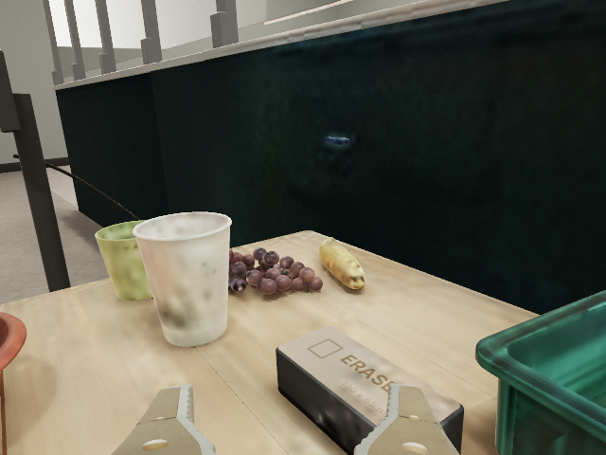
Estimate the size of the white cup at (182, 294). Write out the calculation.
Actual span ≈ 12.8 cm
Edge pixels: (182, 213), (182, 345)
Span in pixels = 345 − 213 = 132 px
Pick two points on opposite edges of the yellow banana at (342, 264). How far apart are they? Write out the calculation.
Actual span ≈ 3.2 cm
Edge pixels: (333, 273), (352, 255)
Span in pixels = √((352 − 333)² + (273 − 255)²) = 26 px
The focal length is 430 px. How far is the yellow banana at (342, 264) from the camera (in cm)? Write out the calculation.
Depth = focal length × actual span / span in pixels = 430 × 3.2 / 26 = 52.9 cm
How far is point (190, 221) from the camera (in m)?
0.431
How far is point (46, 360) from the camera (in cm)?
38.4
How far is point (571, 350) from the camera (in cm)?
27.6
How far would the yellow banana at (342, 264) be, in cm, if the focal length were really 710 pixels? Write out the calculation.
Depth = focal length × actual span / span in pixels = 710 × 3.2 / 26 = 87.4 cm
